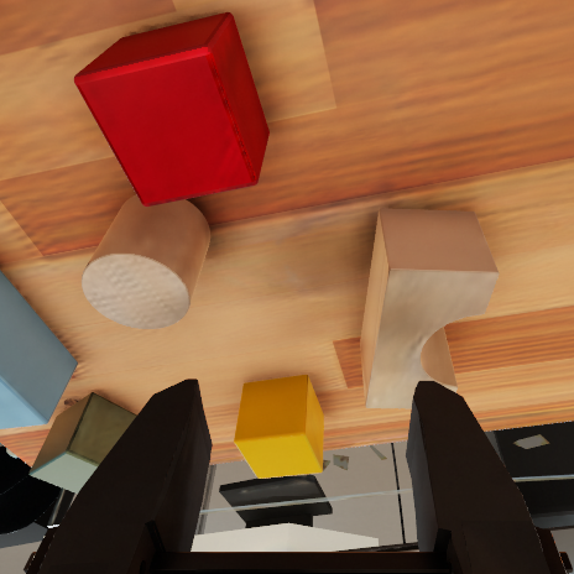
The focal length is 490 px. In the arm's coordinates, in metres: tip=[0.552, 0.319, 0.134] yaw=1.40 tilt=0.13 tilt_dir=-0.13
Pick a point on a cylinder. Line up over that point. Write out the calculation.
Cylinder: at (146, 246)
Going straight down, the gripper lands at: (314, 275)
Error right in the picture ≈ -0.041 m
Error up in the picture ≈ 0.032 m
Picture right, in the arm's axes = (cos(yaw), sin(yaw)) = (cos(1.40), sin(1.40)) = (0.170, 0.985)
Picture up, in the arm's axes = (-sin(yaw), cos(yaw)) = (-0.985, 0.170)
Move = error right × picture right + error up × picture up = -0.041 × (0.170, 0.985) + 0.032 × (-0.985, 0.170) = (-0.038, -0.035) m
Target = tip + move = (0.552, 0.319) + (-0.038, -0.035) = (0.514, 0.284) m
Distance to move = √((-0.038)² + (-0.035)²) = 0.052 m
Lined up to begin with (within 0.02 m)? 0.052 ≥ 0.02, so no
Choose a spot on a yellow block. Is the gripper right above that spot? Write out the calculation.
Yellow block: at (274, 415)
Going straight down, the gripper lands at: (314, 275)
Error right in the picture ≈ -0.017 m
Error up in the picture ≈ -0.057 m
Picture right, in the arm's axes = (cos(yaw), sin(yaw)) = (cos(1.40), sin(1.40)) = (0.170, 0.985)
Picture up, in the arm's axes = (-sin(yaw), cos(yaw)) = (-0.985, 0.170)
Move = error right × picture right + error up × picture up = -0.017 × (0.170, 0.985) + (-0.057) × (-0.985, 0.170) = (0.053, -0.026) m
Target = tip + move = (0.552, 0.319) + (0.053, -0.026) = (0.605, 0.293) m
Distance to move = √(0.053² + (-0.026)²) = 0.059 m
Lined up (within 0.02 m)? 0.059 ≥ 0.02, so no
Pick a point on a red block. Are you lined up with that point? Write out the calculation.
Red block: at (184, 90)
Going straight down, the gripper lands at: (314, 275)
Error right in the picture ≈ -0.023 m
Error up in the picture ≈ 0.073 m
Picture right, in the arm's axes = (cos(yaw), sin(yaw)) = (cos(1.40), sin(1.40)) = (0.170, 0.985)
Picture up, in the arm's axes = (-sin(yaw), cos(yaw)) = (-0.985, 0.170)
Move = error right × picture right + error up × picture up = -0.023 × (0.170, 0.985) + 0.073 × (-0.985, 0.170) = (-0.076, -0.010) m
Target = tip + move = (0.552, 0.319) + (-0.076, -0.010) = (0.476, 0.309) m
Distance to move = √((-0.076)² + (-0.010)²) = 0.077 m
Lined up (within 0.02 m)? 0.077 ≥ 0.02, so no
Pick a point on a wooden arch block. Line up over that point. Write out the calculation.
Wooden arch block: at (427, 265)
Going straight down, the gripper lands at: (314, 275)
Error right in the picture ≈ 0.031 m
Error up in the picture ≈ 0.027 m
Picture right, in the arm's axes = (cos(yaw), sin(yaw)) = (cos(1.40), sin(1.40)) = (0.170, 0.985)
Picture up, in the arm's axes = (-sin(yaw), cos(yaw)) = (-0.985, 0.170)
Move = error right × picture right + error up × picture up = 0.031 × (0.170, 0.985) + 0.027 × (-0.985, 0.170) = (-0.021, 0.035) m
Target = tip + move = (0.552, 0.319) + (-0.021, 0.035) = (0.531, 0.354) m
Distance to move = √((-0.021)² + 0.035²) = 0.041 m
Lined up to begin with (within 0.02 m)? 0.041 ≥ 0.02, so no
